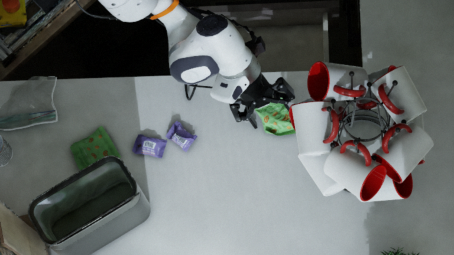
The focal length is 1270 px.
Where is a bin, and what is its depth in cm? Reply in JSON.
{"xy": [106, 185], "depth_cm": 298.3}
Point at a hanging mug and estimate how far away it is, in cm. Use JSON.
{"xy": [369, 182], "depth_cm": 275.4}
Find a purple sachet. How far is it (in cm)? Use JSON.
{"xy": [178, 134], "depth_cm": 303.4}
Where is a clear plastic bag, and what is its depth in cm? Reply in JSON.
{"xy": [28, 107], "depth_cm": 307.7}
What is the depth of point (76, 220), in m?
3.00
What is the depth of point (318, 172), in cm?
283.5
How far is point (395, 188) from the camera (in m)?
2.79
